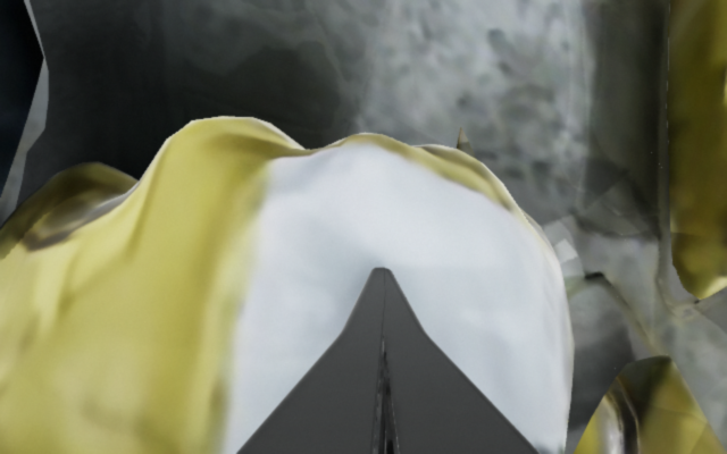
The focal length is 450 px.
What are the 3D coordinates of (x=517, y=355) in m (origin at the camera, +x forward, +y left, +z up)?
(0.137, -0.046, -0.039)

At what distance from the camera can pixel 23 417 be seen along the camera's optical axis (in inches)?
4.27

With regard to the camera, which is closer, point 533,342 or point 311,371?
point 311,371

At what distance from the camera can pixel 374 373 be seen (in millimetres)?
67

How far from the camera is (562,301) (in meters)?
0.17

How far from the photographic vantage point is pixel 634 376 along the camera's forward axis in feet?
0.88

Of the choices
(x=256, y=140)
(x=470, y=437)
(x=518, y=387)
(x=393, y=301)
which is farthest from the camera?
(x=518, y=387)

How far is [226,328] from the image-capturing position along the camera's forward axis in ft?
0.36

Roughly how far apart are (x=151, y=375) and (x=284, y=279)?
0.04 metres

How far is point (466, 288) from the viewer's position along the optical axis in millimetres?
124

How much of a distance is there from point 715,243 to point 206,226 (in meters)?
0.26

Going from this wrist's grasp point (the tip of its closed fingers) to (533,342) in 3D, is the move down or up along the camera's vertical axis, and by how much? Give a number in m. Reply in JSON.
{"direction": "down", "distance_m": 0.021}

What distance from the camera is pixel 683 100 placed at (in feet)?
0.79

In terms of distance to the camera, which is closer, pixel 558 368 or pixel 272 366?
pixel 272 366

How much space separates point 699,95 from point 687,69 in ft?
0.05

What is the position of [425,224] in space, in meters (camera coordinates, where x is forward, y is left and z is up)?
(0.116, -0.016, 0.001)

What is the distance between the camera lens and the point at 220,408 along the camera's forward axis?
0.11m

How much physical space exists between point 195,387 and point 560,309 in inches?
5.00

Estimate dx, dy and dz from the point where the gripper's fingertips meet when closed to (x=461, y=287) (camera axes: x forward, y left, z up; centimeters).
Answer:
(0.7, -2.2, -0.1)

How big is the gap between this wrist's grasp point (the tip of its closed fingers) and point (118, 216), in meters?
0.07

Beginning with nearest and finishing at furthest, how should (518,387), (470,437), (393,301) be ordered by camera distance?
(470,437), (393,301), (518,387)

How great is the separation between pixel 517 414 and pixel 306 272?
3.27 inches

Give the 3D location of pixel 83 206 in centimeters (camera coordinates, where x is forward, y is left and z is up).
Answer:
(14.0, 8.6, 0.6)

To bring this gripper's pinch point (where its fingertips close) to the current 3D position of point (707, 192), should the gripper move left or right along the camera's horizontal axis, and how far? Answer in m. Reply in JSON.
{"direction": "right", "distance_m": 0.171}

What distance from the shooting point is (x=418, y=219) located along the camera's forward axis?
11.5cm
